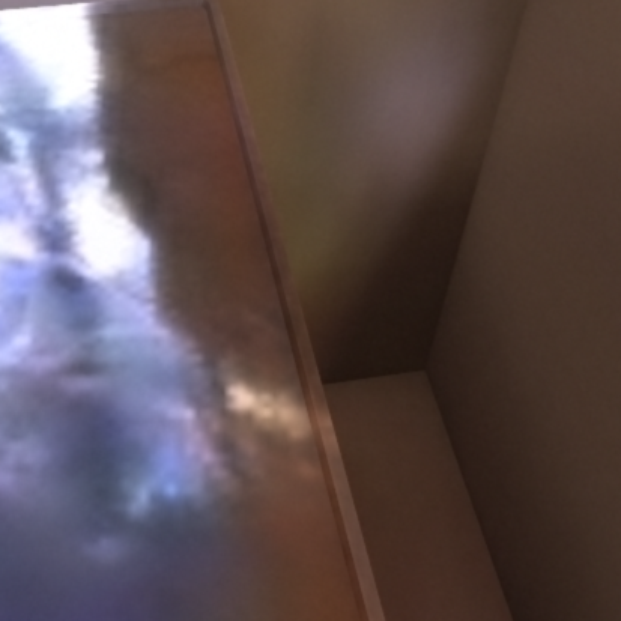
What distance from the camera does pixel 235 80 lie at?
458 mm

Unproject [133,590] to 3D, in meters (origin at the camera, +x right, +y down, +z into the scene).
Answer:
(-0.055, 0.086, 0.303)

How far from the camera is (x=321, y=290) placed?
0.734m

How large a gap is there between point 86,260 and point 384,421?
0.463 metres

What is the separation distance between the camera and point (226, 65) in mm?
464

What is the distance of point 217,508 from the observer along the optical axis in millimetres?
323

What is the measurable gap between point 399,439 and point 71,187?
45.3 centimetres

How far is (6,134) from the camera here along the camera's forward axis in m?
0.429

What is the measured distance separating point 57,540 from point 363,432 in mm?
508

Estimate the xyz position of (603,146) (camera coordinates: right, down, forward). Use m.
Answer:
(0.144, -0.081, 0.511)

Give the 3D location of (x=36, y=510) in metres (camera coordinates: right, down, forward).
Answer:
(-0.089, 0.065, 0.317)

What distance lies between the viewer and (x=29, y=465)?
12.89 inches

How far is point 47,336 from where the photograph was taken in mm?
362

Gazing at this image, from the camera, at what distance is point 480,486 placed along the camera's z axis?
2.451ft

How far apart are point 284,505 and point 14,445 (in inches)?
3.69

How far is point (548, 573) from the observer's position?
642 mm
